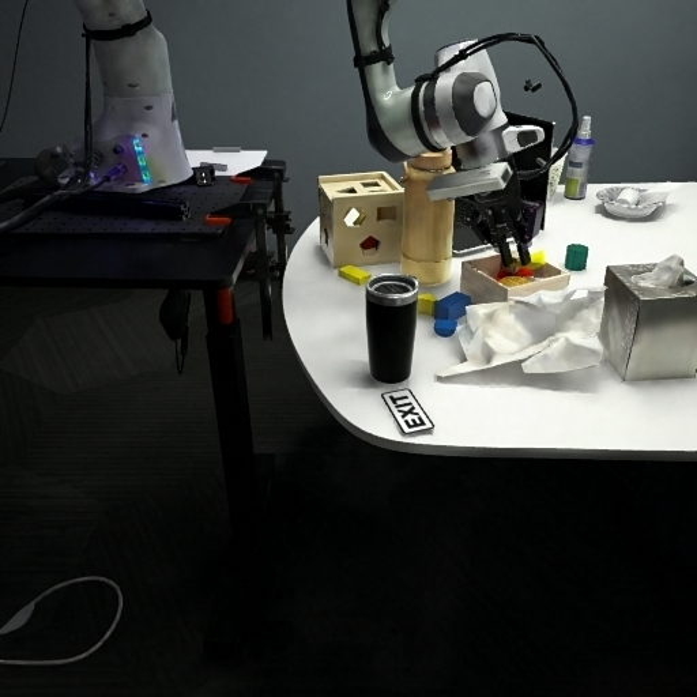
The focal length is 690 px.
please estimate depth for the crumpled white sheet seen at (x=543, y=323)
~1.01 m
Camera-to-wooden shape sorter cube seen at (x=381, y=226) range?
~1.31 m
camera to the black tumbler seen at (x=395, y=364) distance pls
~0.95 m
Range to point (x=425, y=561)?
~1.65 m
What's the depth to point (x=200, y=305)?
~2.87 m
